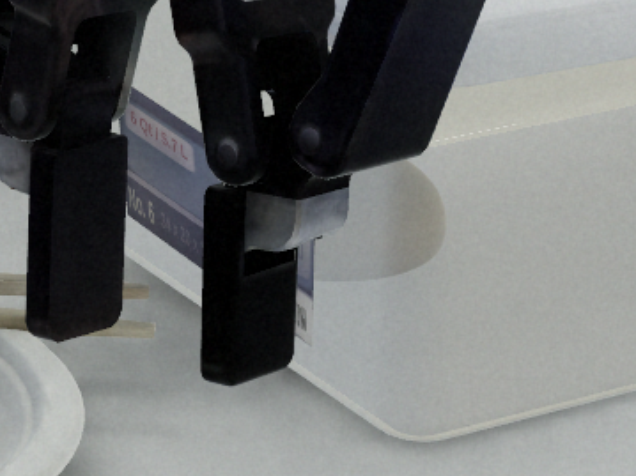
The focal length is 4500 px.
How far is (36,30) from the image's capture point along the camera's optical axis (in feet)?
2.733

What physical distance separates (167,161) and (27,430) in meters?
0.108

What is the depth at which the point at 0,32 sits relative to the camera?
33.57 inches

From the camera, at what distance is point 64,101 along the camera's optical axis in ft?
2.762

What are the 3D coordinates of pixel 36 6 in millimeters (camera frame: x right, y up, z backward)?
(-52, 43, -827)

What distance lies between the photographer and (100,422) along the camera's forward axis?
108.1 centimetres

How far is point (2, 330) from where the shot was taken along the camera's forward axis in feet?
3.540

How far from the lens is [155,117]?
3.678ft

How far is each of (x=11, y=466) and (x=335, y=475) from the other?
9.0 centimetres

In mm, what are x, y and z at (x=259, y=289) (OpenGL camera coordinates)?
(-11, -9, -826)

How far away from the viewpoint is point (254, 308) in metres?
0.826

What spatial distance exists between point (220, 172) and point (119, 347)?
31.1 centimetres

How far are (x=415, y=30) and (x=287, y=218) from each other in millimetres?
47

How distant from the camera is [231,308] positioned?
2.694ft

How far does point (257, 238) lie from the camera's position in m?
0.817

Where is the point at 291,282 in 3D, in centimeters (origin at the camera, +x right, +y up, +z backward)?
(-0.5, -0.8, -83.4)

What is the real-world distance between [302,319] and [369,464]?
0.042m
